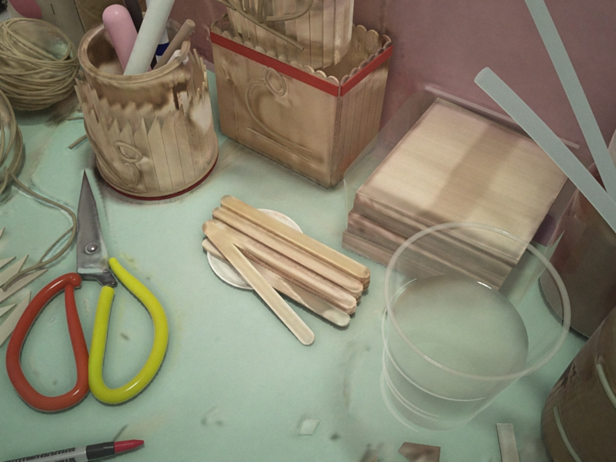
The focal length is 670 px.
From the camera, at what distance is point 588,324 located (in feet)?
1.44

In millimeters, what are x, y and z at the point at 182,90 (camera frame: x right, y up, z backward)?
(-89, 99, -475)

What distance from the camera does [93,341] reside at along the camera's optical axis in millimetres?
437

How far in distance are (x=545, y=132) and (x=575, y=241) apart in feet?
0.62

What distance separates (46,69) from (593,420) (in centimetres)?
46.6

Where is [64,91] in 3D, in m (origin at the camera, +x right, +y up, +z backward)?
(-0.203, 0.116, -0.558)

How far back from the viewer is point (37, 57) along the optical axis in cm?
53.8

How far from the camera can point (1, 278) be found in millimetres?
473

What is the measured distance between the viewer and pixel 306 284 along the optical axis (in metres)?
0.46

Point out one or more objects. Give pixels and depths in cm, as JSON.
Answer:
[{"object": "craft stick pen holder", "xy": [174, 136], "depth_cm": 48.2}, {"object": "wooden craft stick", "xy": [286, 290], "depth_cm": 46.5}, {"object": "white glue sticks", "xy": [545, 20], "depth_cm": 28.5}]

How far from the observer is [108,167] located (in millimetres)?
507

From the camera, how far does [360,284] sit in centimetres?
45.7

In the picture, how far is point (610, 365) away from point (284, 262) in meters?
0.22

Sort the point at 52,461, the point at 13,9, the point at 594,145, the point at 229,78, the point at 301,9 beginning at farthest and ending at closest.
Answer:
the point at 13,9 → the point at 229,78 → the point at 301,9 → the point at 52,461 → the point at 594,145

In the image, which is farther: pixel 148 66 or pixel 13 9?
pixel 13 9

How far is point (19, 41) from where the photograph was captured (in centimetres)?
53.4

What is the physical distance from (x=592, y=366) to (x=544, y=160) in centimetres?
17.5

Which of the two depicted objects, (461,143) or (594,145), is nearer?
(594,145)
